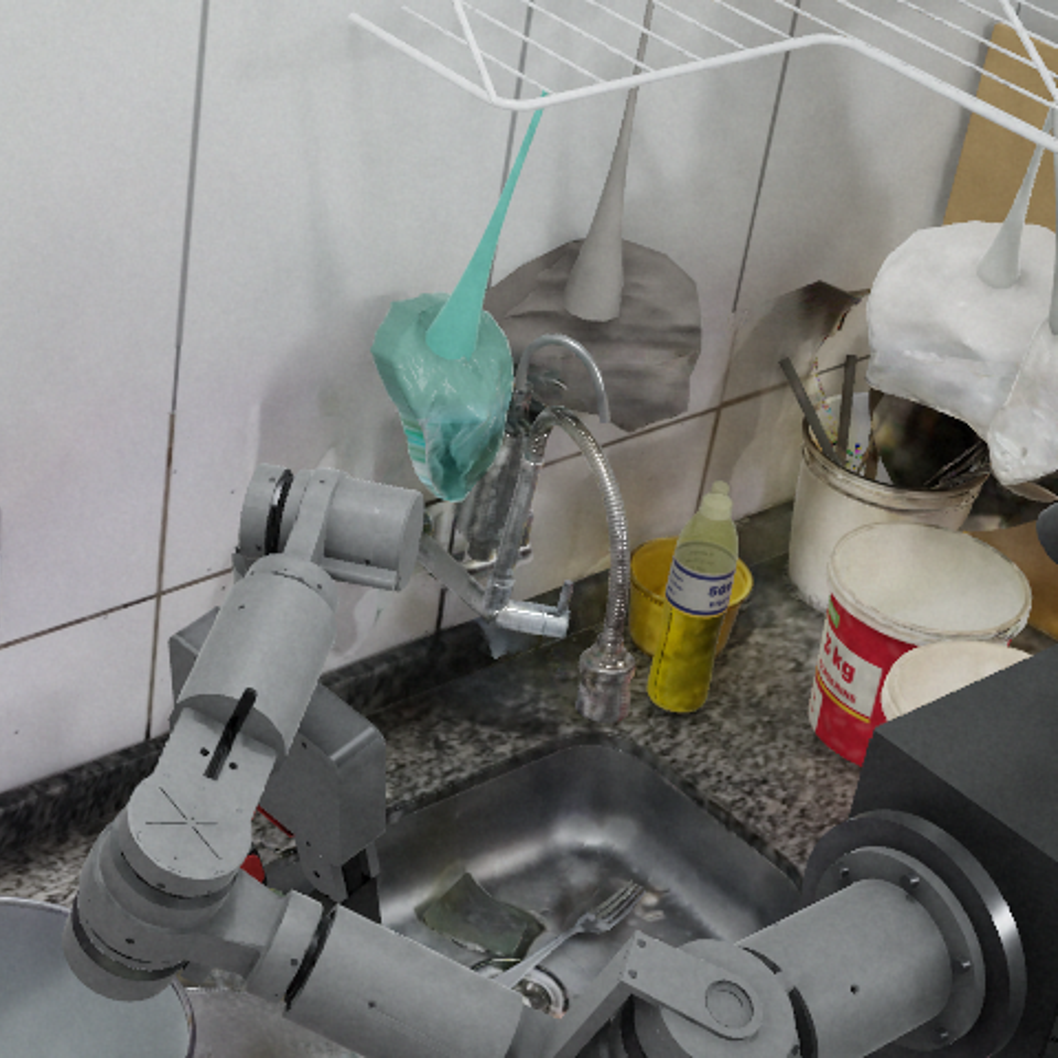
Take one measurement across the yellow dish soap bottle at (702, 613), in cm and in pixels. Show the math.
Physical size ≈ 5.7 cm
Edges: (663, 606), (724, 618)
Apparent size = √((724 − 663)² + (618 − 606)²) = 62 px
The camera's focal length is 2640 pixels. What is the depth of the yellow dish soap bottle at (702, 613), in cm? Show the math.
Distance from the camera = focal length × physical size / apparent size = 2640 × 5.7 / 62 = 242.7 cm
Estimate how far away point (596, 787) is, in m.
2.47
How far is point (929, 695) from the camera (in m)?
2.33
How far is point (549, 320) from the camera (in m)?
2.30
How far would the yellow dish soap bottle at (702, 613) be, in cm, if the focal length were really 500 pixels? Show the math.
Distance from the camera = focal length × physical size / apparent size = 500 × 5.7 / 62 = 46.0 cm
